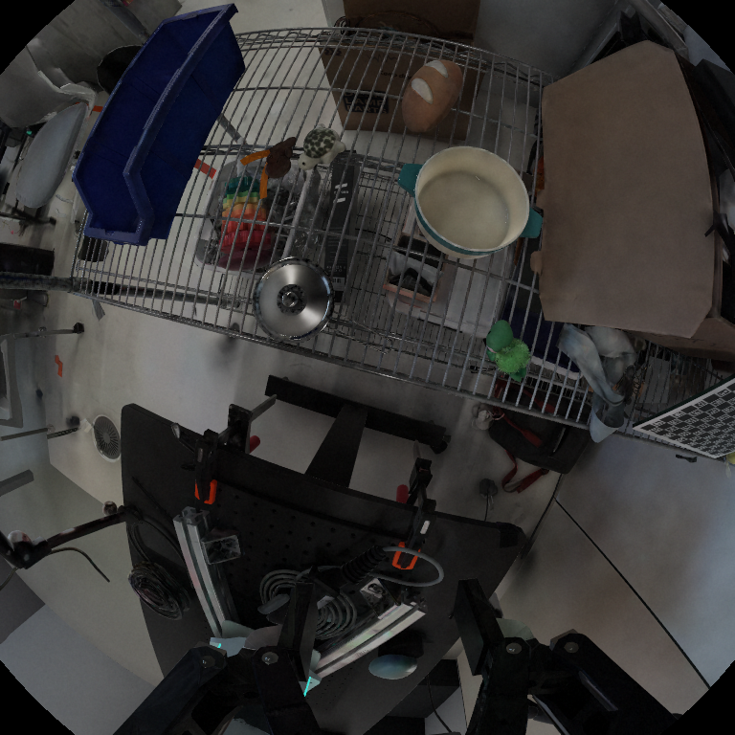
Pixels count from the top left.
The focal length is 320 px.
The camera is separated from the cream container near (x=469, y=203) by 13.6in.
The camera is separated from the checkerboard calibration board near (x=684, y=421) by 11.5in.
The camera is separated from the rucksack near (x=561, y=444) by 36.3in.
